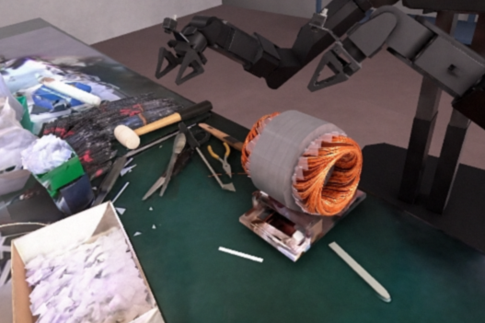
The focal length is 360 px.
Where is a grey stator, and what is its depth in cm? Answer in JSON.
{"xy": [290, 164], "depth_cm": 50.8}
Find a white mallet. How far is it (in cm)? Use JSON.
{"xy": [121, 135], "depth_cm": 89.3}
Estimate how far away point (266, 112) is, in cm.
252.2
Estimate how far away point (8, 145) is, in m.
0.710
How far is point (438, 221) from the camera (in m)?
1.226
